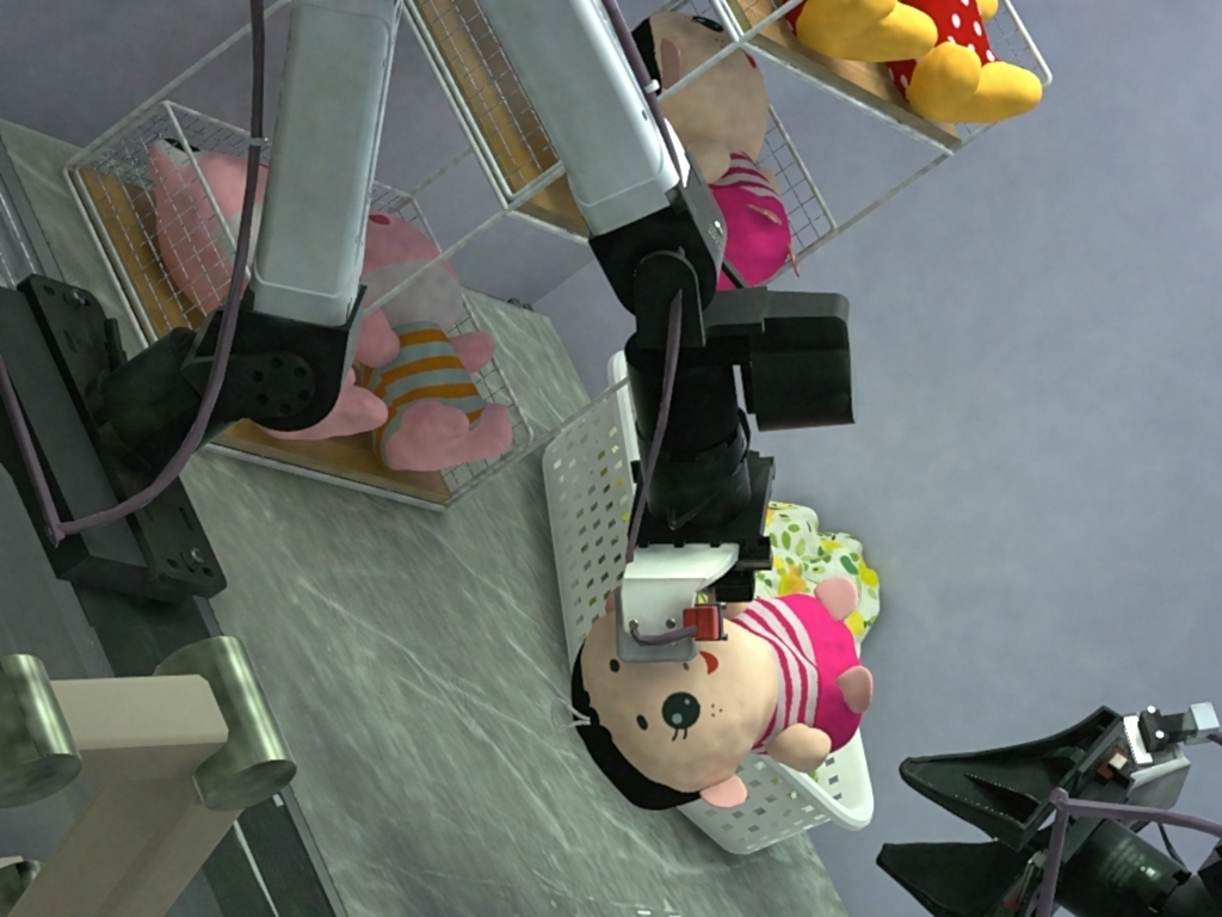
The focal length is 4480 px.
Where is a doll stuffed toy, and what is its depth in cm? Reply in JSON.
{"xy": [739, 703], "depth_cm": 248.7}
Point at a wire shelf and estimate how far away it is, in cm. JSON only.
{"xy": [180, 134], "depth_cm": 263.6}
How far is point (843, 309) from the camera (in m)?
2.397
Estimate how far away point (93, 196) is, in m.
2.659
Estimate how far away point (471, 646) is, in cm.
278.2
